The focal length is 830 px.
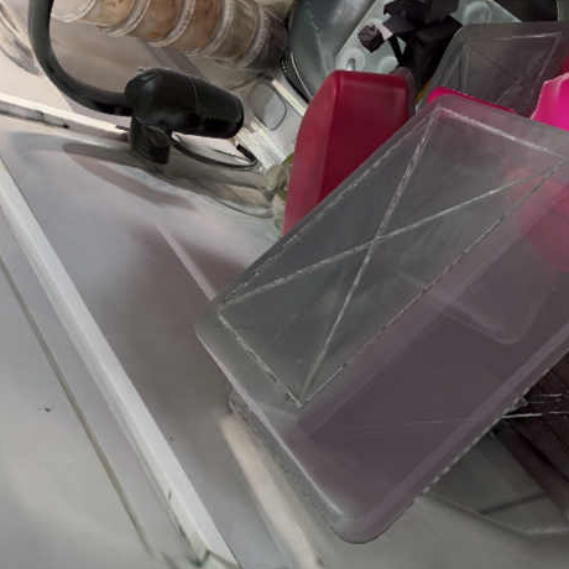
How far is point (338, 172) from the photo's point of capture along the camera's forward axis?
0.842 meters

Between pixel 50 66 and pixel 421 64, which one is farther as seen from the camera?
pixel 421 64

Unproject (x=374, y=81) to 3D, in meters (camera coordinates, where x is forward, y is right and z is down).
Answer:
(0.861, 0.093, -0.212)

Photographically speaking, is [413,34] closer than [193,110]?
No

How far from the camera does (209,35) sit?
3.910ft

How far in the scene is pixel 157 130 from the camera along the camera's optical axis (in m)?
0.993

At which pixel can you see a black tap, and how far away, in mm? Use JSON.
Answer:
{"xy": [170, 97], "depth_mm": 976}

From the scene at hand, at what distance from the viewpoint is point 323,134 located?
0.872 metres

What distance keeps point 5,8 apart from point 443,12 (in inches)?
23.30

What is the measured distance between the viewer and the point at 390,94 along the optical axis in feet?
2.780

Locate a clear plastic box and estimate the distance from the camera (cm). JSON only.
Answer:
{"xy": [353, 382], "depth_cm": 53.9}

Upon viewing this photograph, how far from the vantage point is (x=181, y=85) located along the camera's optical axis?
98.8 centimetres

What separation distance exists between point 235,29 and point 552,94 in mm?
629

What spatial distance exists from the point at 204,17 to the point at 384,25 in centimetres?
25.3

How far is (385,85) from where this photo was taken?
33.65 inches

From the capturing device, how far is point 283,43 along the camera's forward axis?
129.7 centimetres

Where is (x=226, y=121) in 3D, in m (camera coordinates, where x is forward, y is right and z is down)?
(1.056, -0.074, -0.209)

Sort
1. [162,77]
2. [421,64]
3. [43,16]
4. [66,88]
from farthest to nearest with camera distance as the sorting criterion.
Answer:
[421,64] > [162,77] > [66,88] > [43,16]

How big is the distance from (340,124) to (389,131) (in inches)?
2.02
